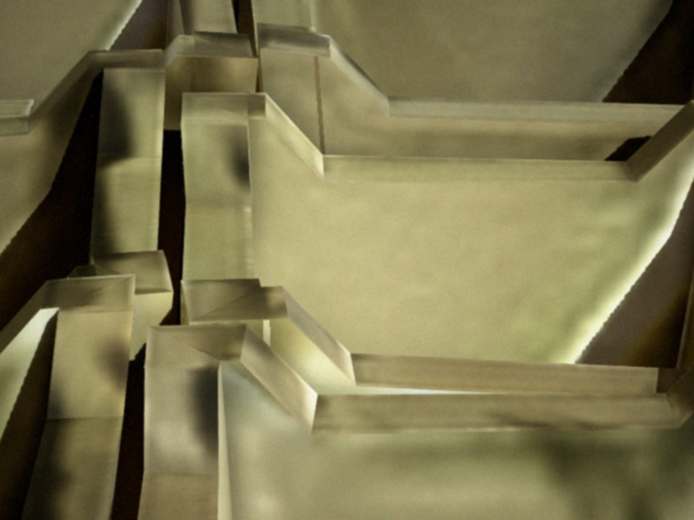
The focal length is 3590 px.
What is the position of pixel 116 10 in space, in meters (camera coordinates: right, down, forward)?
(-0.041, -0.045, 0.641)

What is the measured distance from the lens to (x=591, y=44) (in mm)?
648

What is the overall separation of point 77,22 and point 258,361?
0.193 m

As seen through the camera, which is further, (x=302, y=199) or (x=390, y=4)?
(x=390, y=4)

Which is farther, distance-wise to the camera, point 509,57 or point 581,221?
point 509,57

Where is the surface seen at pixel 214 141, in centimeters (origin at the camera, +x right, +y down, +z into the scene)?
(-2.0, -1.8, 53.8)

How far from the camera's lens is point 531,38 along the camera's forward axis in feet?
2.120

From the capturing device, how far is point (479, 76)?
64.8 centimetres

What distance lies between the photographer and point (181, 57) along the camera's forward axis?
0.560 metres

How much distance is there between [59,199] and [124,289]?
0.303 ft

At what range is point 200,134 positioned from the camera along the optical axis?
1.768 feet

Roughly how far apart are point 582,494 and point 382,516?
0.086 ft

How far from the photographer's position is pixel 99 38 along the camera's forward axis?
0.642 m

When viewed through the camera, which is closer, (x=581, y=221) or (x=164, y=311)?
(x=164, y=311)

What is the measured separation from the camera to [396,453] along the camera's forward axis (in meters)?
0.461

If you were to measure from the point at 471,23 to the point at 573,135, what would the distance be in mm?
79

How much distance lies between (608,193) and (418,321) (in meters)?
0.035

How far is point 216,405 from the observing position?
453mm

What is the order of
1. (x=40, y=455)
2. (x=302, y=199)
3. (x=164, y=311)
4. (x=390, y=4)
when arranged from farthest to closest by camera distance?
1. (x=390, y=4)
2. (x=302, y=199)
3. (x=164, y=311)
4. (x=40, y=455)

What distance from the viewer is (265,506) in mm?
463

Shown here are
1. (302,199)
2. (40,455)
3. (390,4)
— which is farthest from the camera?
(390,4)

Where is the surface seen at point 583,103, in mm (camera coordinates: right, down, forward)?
(38, -25, 576)

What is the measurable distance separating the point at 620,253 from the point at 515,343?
2.2 centimetres
